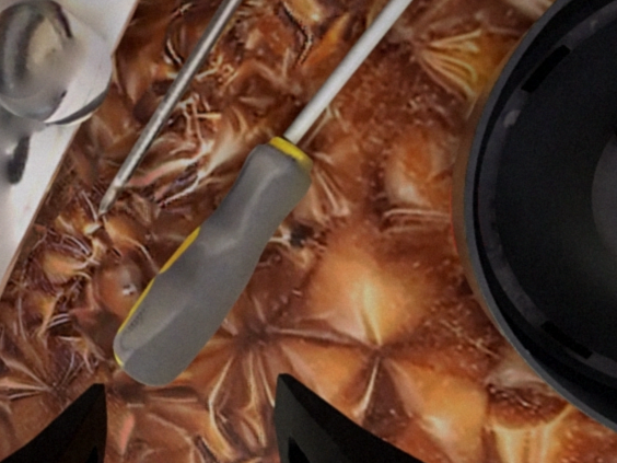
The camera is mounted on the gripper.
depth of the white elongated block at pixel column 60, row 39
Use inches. Estimated at 5.0 in.
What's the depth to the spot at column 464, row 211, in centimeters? Around 15.6 cm.
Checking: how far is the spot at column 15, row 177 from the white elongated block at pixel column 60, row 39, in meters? Straight line: 0.061 m.
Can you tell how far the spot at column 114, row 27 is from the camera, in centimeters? Maybe 15.1 cm.
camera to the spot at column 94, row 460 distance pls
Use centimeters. That's 9.3 cm.
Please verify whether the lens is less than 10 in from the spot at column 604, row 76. yes
